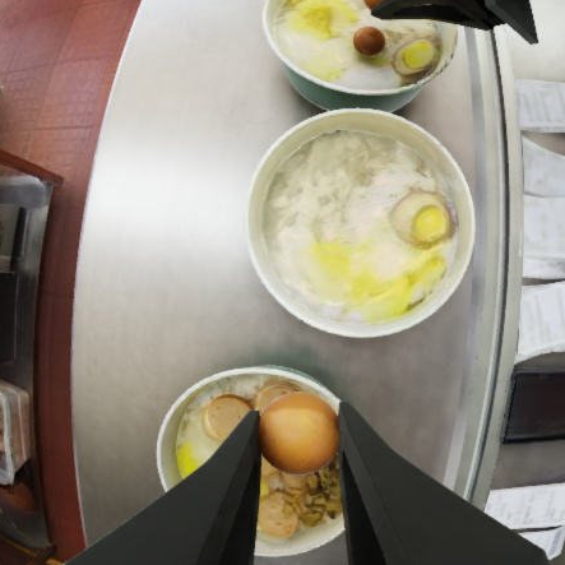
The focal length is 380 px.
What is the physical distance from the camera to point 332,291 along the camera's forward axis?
26.6 cm

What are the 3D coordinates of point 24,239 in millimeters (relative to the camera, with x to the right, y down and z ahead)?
(-862, -144, 1071)

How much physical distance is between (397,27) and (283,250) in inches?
8.77

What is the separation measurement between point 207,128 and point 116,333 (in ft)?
0.69

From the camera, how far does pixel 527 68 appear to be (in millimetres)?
302

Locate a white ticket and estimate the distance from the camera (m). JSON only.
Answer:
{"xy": [546, 167], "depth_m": 0.299}

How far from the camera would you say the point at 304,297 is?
27.3 centimetres

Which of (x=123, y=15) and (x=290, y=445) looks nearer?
(x=290, y=445)

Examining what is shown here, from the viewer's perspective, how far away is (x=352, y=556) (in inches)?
3.01

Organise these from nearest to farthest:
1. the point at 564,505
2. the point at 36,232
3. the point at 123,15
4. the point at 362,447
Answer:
the point at 362,447 → the point at 564,505 → the point at 36,232 → the point at 123,15

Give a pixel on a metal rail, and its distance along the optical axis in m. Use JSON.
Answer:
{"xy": [498, 216], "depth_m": 0.288}

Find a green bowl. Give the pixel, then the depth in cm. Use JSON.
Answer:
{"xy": [434, 148], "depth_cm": 25.2}

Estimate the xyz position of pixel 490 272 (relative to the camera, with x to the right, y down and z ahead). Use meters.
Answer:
(0.174, -0.009, 0.287)

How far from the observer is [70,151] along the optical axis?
1.15m

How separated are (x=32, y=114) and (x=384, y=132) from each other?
1497 millimetres

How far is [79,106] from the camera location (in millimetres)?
1153

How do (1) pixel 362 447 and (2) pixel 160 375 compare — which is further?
(2) pixel 160 375

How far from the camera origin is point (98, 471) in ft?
1.10

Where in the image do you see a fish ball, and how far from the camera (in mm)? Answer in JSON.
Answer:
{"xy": [302, 449], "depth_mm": 96}

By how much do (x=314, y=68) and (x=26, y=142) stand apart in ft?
4.60

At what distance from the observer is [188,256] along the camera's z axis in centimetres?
33.0
